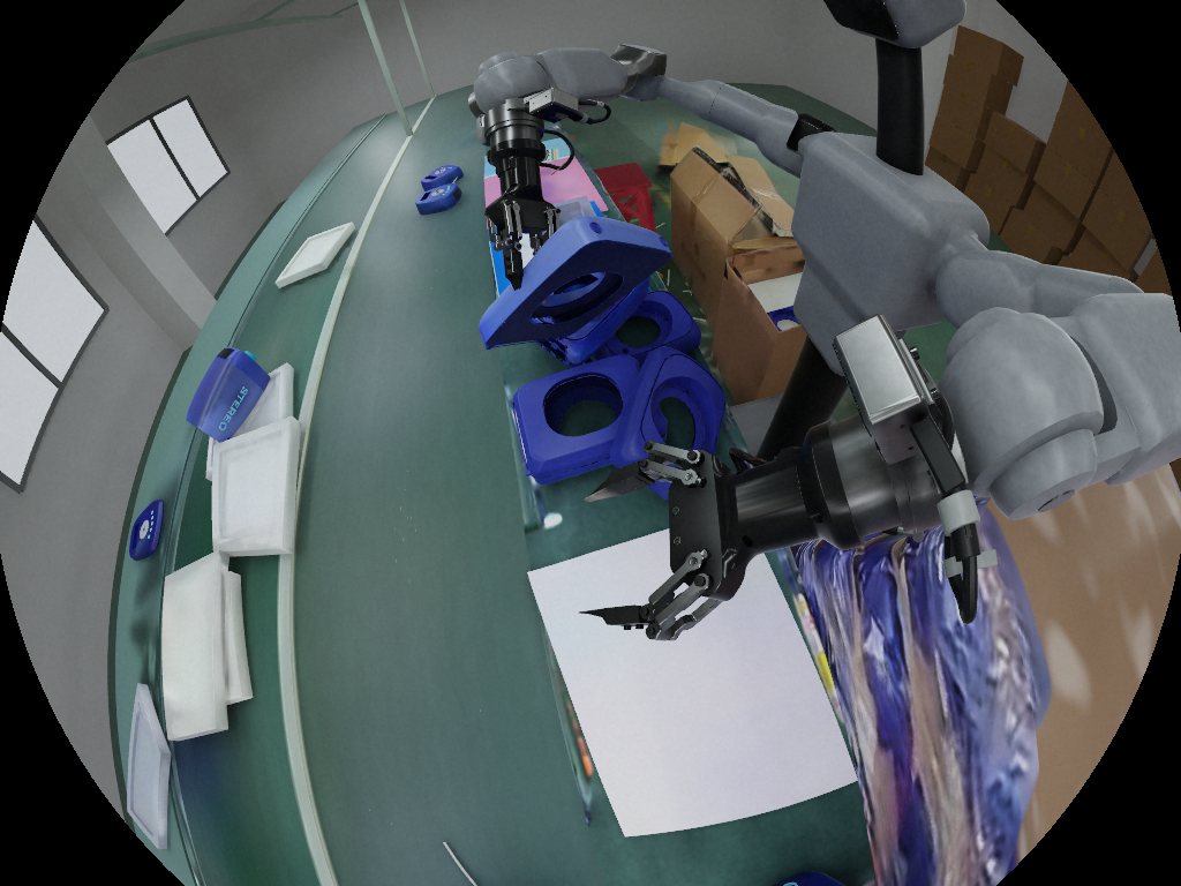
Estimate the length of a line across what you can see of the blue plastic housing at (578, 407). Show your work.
Real span ≈ 17.6 cm
Opposite edges: (566, 369), (597, 468)
Apparent span = √((597 - 566)² + (468 - 369)²) = 104 px
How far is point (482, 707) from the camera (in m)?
0.530
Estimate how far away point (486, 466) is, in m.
0.741
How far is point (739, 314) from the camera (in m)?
1.307
